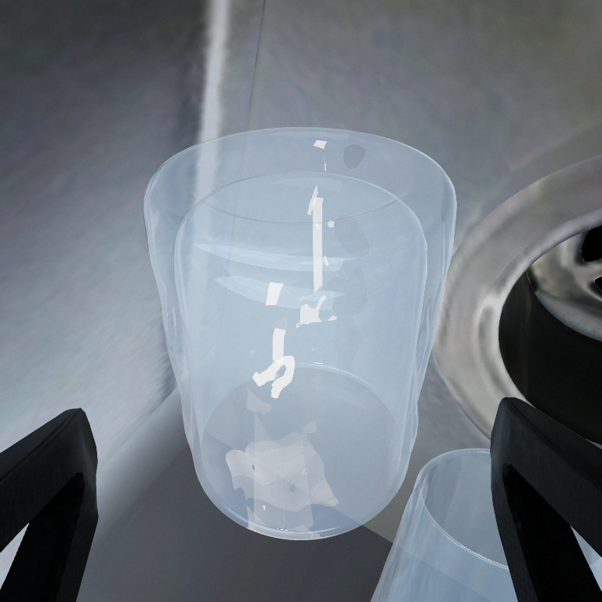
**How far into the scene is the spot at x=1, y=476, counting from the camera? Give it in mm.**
Roughly 73mm

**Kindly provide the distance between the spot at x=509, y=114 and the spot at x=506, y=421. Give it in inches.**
Roughly 2.7in

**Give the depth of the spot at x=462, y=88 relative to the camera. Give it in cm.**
Roughly 11.7cm

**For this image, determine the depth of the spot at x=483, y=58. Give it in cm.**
Roughly 11.2cm

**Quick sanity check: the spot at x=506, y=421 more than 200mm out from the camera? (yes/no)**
No

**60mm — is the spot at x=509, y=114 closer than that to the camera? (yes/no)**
No

